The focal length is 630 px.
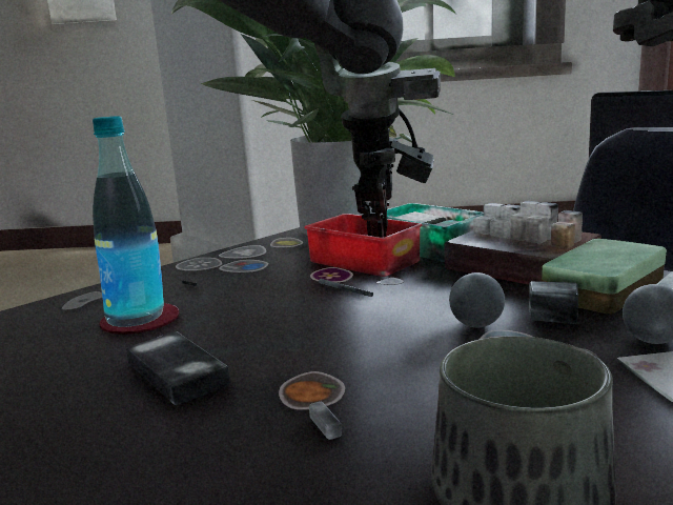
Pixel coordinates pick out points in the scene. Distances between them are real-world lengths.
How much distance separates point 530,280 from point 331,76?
0.348m

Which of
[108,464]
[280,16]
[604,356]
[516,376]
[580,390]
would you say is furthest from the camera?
[280,16]

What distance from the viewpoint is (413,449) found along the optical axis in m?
0.457

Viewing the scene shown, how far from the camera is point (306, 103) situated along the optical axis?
1.020 metres

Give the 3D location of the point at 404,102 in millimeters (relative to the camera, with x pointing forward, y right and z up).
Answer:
(922, 99, 218)

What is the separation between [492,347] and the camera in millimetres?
418

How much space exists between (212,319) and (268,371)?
0.162 m

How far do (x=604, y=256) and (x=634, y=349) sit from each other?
165mm

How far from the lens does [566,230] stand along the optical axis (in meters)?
0.769

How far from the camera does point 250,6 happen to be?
2.210 feet

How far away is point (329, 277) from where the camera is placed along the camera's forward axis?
0.844m

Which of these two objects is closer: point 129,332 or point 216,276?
point 129,332

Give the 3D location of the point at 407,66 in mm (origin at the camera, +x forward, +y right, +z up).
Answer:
(1073, 120, 314)

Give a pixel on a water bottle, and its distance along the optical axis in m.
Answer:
(119, 260), 0.687 m

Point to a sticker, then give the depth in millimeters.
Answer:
(310, 391), 546 millimeters

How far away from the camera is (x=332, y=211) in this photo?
1015 millimetres

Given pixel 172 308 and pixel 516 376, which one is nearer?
pixel 516 376

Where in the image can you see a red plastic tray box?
(359, 249)

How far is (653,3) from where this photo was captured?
19.5 centimetres

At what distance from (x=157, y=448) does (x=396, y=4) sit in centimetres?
54.6
